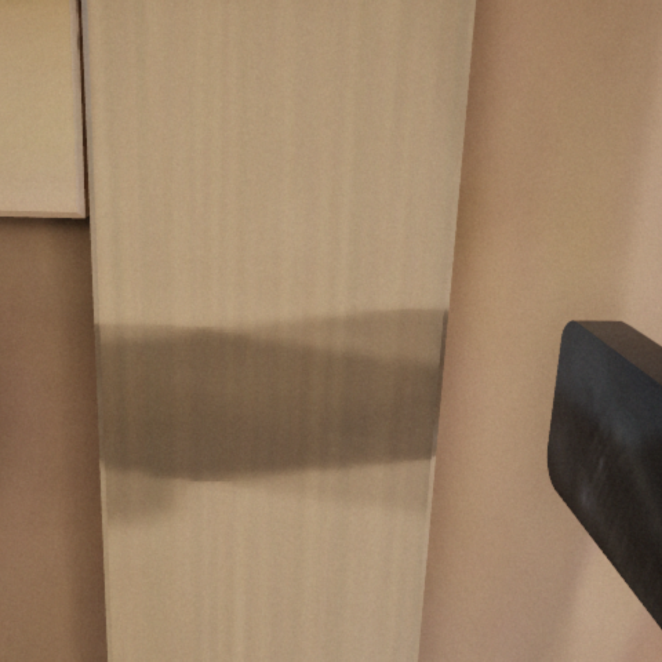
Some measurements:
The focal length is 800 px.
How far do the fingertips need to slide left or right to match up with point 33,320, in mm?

Left by 36 mm.

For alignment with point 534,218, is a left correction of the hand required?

No.

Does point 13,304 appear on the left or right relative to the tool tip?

Left.

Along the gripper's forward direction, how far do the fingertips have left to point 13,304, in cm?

1.9 cm.

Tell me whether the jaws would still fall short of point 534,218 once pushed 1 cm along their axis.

Yes.

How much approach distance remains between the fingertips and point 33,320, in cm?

1.9 cm.

